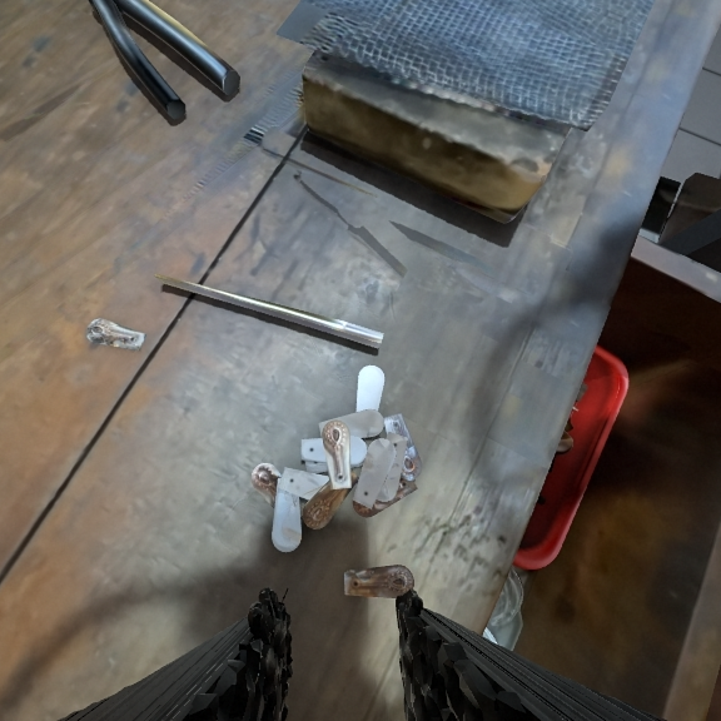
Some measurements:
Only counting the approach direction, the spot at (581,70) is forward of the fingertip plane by 74 mm.
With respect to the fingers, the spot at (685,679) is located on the right.
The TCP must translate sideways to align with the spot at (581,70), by 107 mm right.
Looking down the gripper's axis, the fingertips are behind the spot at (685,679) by 128 mm.
